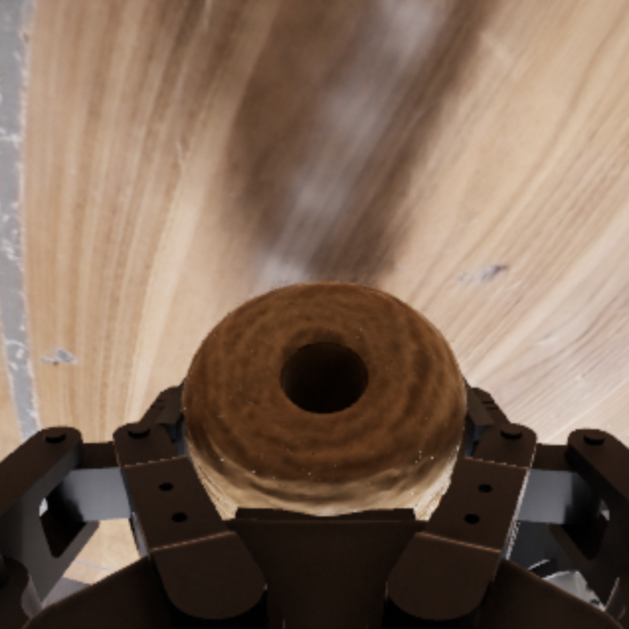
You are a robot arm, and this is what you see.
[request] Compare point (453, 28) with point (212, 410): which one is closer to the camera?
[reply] point (212, 410)
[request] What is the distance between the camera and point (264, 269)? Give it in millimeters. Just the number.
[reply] 220
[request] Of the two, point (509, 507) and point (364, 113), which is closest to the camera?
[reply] point (509, 507)
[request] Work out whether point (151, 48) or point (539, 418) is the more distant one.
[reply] point (539, 418)
